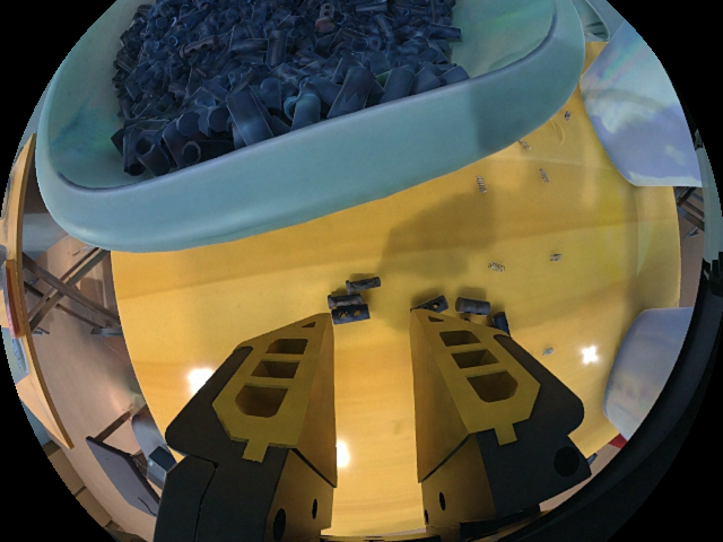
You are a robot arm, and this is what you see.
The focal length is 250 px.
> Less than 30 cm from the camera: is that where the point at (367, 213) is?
yes
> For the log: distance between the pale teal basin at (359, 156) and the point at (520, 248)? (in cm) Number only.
12.9
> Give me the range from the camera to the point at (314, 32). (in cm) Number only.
9.0
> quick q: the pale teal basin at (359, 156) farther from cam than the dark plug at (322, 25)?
no
